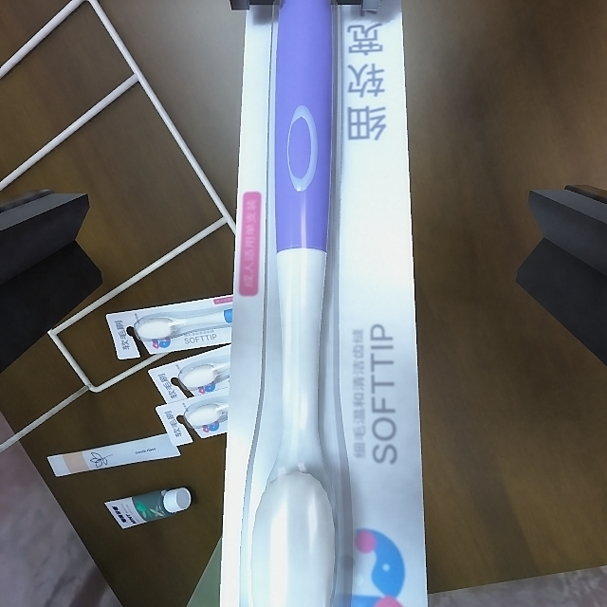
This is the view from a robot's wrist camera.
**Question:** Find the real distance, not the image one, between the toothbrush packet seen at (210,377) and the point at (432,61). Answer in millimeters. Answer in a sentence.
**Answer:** The toothbrush packet seen at (210,377) and the point at (432,61) sit about 287 millimeters from each other.

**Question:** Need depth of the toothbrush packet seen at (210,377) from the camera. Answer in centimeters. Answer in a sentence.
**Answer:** The toothbrush packet seen at (210,377) is at a depth of 42.1 centimeters.

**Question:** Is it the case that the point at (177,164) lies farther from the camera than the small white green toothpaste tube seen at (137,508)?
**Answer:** no

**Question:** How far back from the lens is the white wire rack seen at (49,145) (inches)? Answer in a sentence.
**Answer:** The distance from the camera to the white wire rack seen at (49,145) is 15.7 inches.

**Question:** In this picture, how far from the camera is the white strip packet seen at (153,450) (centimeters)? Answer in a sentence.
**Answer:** The camera sees the white strip packet seen at (153,450) at a depth of 47.9 centimeters.

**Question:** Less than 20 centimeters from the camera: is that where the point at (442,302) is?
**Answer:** no

